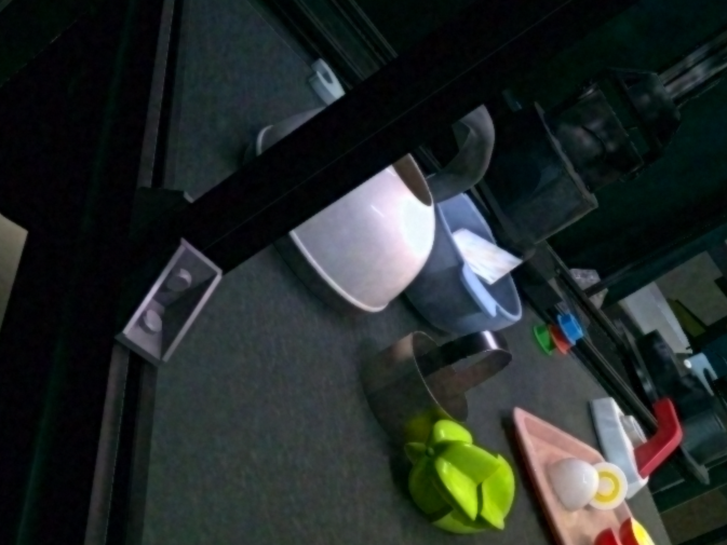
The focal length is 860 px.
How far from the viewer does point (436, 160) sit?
0.820 m

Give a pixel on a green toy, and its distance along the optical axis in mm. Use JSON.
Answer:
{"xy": [457, 479], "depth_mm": 420}

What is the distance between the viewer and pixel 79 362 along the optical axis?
27.8 centimetres

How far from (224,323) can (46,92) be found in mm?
692

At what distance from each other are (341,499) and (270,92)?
30.3 centimetres

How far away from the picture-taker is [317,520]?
0.353 meters

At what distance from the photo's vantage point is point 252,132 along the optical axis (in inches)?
20.27

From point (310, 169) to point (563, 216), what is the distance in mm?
612

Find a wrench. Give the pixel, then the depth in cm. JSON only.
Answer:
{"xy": [324, 73], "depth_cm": 69.1}

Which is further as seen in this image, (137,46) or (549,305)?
(549,305)

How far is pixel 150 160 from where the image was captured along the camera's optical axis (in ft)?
1.157

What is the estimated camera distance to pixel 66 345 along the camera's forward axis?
0.927 feet

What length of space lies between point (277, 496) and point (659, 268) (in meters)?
1.051

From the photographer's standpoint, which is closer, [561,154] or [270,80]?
[270,80]

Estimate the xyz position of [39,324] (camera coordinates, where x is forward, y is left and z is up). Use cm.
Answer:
(29.4, 11.1, -1.8)

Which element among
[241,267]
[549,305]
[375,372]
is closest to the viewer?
[241,267]

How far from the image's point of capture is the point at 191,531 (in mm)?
285

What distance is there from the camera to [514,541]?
0.529 metres

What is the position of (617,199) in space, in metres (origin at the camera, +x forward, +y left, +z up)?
(1.136, -0.332, 0.096)
